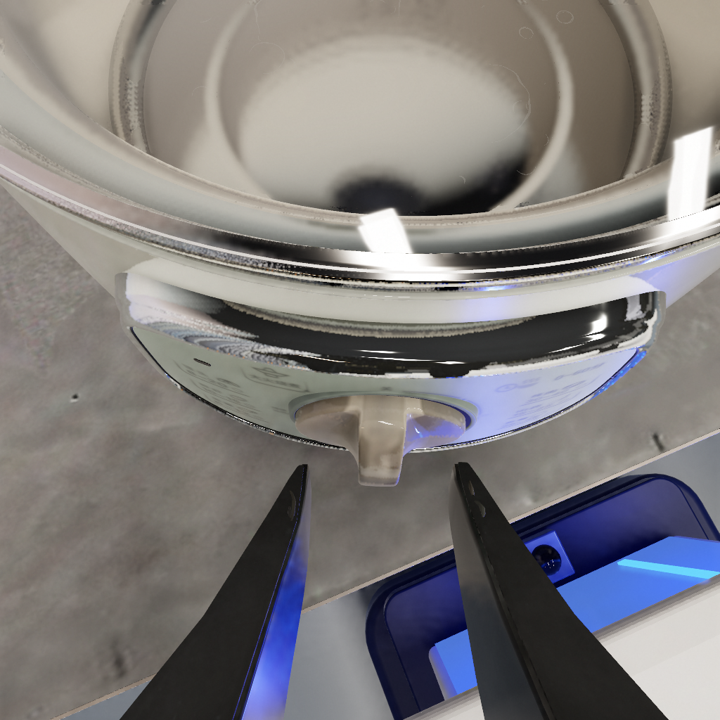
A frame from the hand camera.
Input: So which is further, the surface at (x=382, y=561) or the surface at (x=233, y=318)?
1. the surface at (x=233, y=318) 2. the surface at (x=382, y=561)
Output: 2. the surface at (x=382, y=561)
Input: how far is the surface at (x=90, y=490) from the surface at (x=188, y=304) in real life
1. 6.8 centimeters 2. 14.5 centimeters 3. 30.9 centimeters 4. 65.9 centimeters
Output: 2. 14.5 centimeters
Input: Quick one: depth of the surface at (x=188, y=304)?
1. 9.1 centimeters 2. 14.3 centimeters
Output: 1. 9.1 centimeters
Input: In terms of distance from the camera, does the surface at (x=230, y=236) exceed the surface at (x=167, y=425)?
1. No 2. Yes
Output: 1. No
